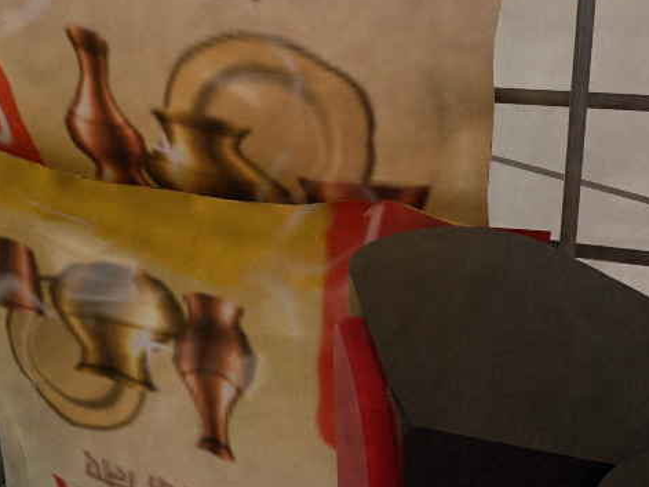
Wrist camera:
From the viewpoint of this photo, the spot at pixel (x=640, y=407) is 8 cm away.
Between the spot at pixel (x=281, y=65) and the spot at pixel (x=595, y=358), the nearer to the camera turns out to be the spot at pixel (x=595, y=358).
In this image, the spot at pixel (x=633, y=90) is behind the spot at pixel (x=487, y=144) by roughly 45 cm.
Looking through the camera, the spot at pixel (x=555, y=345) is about 9 cm away.
